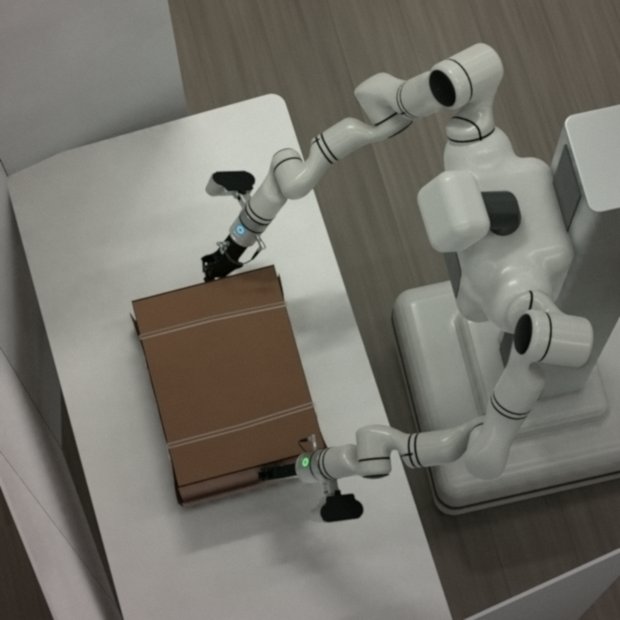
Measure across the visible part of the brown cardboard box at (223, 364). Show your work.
True span ≈ 40.9 cm
Endpoints: (202, 282), (255, 488)
Span in pixels = √((255 − 202)² + (488 − 282)²) = 213 px
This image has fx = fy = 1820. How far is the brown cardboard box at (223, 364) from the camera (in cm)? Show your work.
Distance = focal length × true span ÷ span in pixels = 1820 × 40.9 ÷ 213 = 349.5 cm
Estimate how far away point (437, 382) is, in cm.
403.5
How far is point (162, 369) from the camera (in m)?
3.432
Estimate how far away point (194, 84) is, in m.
4.579
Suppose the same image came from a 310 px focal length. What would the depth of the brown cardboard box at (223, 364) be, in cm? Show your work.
Distance = focal length × true span ÷ span in pixels = 310 × 40.9 ÷ 213 = 59.5 cm
